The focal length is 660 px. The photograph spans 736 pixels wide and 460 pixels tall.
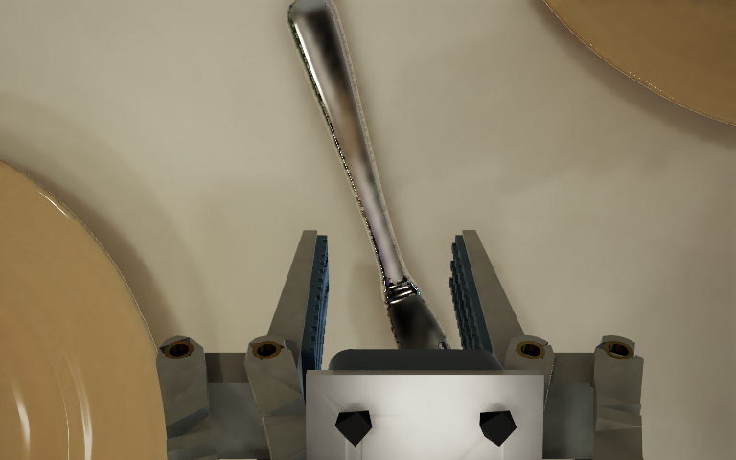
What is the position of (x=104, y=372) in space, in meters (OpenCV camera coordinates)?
(-0.088, 0.048, 0.220)

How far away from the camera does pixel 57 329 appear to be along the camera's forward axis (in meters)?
0.223

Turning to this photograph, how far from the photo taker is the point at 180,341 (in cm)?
14.0

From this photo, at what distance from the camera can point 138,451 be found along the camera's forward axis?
0.218 m

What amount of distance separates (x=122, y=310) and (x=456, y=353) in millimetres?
159

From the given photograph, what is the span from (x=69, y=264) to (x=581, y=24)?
0.190 metres

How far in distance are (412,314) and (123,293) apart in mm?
100

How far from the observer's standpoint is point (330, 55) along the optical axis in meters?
0.236

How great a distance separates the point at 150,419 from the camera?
0.217 m

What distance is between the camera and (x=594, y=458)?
0.114m

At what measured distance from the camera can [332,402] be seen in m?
0.075

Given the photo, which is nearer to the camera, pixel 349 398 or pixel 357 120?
pixel 349 398

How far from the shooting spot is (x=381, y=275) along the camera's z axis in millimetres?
236

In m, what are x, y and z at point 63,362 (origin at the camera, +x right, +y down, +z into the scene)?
(-0.104, 0.045, 0.224)

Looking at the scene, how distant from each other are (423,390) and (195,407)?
63mm

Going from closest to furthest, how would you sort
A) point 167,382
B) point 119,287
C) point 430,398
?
1. point 430,398
2. point 167,382
3. point 119,287

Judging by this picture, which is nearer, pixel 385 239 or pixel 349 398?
pixel 349 398
